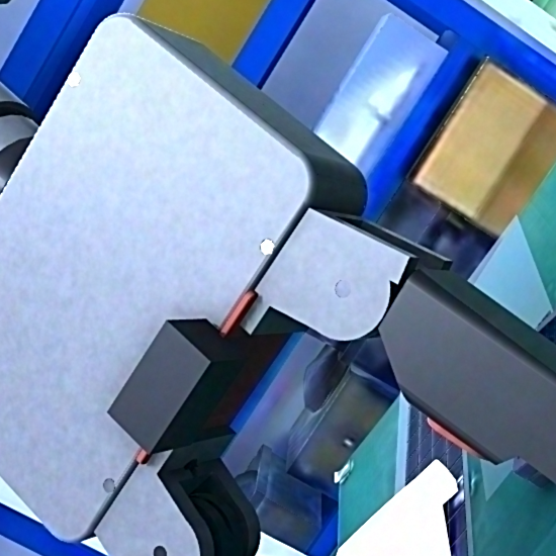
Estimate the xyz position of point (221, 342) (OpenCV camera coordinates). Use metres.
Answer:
(-0.019, 0.022, 0.349)

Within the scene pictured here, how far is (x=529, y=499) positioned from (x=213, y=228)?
283mm

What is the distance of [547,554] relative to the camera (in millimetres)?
489

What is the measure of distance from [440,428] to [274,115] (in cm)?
13.0

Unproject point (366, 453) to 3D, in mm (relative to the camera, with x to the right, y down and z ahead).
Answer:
(81, 161, 910)

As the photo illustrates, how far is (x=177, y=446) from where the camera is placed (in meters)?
0.35

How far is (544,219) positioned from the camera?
810 mm

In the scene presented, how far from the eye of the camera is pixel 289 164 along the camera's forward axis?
13.50 inches

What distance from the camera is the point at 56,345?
0.39 m

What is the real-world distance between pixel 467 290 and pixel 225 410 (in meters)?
0.11

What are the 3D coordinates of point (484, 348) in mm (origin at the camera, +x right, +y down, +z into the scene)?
(65, 22, 309)

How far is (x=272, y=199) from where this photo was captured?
1.135 ft

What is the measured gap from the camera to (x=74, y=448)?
0.39 meters

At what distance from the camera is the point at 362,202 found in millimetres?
372

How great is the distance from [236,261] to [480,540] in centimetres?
30.2

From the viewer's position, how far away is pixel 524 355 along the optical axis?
303 mm
